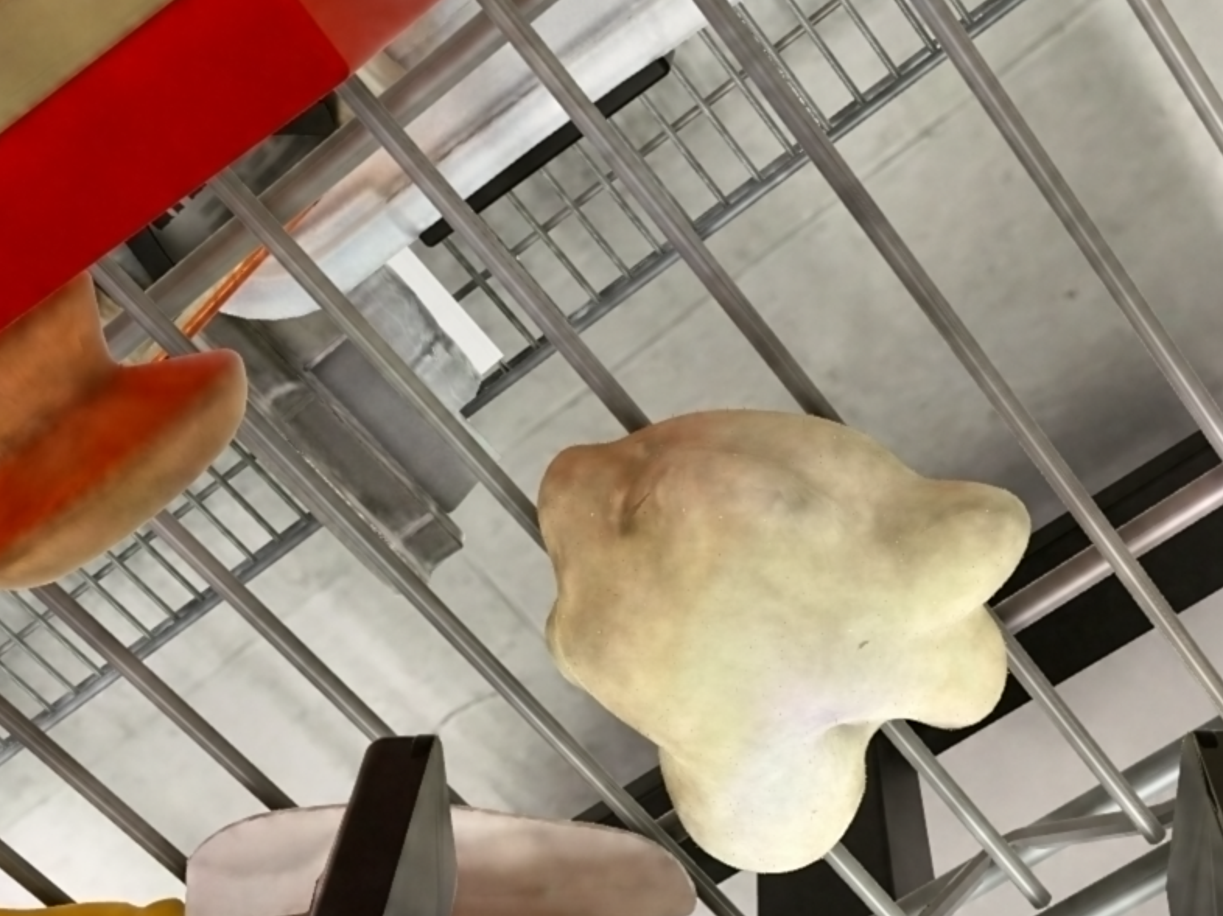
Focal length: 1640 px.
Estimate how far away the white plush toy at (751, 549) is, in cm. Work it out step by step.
Actual size ≈ 4.7 cm
Edges: (645, 427), (898, 718)
Size in the image = √((898 - 645)² + (718 - 427)²) = 386 px
Distance from the camera = focal length · actual size / size in the image = 1640 · 4.7 / 386 = 20.0 cm
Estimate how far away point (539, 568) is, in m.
1.044
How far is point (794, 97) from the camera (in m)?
0.194
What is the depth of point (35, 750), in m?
0.236
